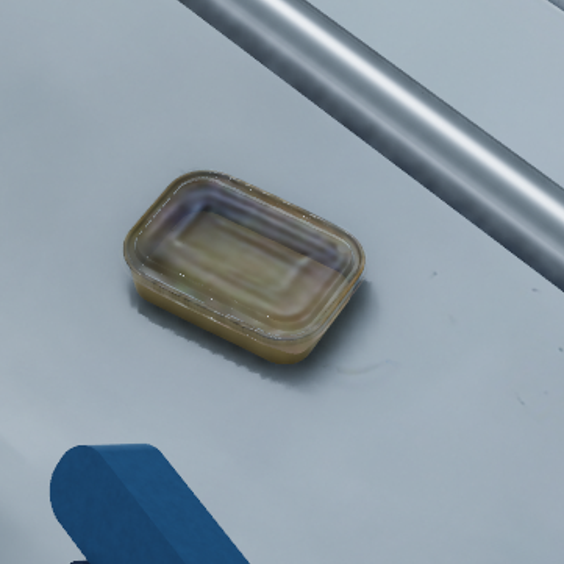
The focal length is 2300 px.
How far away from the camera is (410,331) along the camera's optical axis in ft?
5.541

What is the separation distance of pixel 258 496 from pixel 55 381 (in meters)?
0.174

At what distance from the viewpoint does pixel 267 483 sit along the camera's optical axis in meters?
1.596

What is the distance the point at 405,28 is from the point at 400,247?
240mm

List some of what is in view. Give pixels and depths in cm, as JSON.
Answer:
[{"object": "clear takeout box lid", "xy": [239, 255], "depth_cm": 167.1}]

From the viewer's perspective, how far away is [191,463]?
1.605m

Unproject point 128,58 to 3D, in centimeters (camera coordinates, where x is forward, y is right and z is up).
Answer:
(186.0, -12.4, 18.1)

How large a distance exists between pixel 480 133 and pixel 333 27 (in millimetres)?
50

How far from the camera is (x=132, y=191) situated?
1.767m

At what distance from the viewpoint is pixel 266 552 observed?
1.560 meters

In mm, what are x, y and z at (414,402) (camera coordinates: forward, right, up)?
(1647, 95, -86)

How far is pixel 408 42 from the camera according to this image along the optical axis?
6.187 ft

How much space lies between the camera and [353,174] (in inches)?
70.41

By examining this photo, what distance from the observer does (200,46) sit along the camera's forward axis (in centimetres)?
187.3
